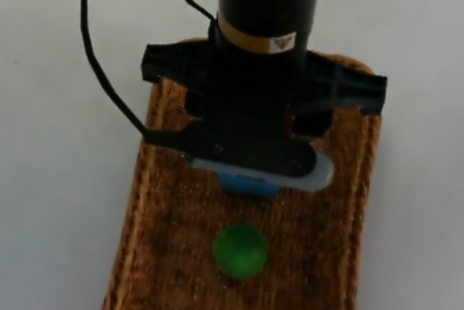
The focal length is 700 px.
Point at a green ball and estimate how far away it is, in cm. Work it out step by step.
Position in the image: (246, 246)
Opposite edges: (214, 250), (267, 250)
Apparent span = 267 − 214 = 53 px
True span ≈ 4.3 cm
Distance = focal length × true span / apparent span = 700 × 4.3 / 53 = 56.8 cm
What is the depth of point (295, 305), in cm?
58.8
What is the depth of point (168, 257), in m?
0.629
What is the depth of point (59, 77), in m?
0.703
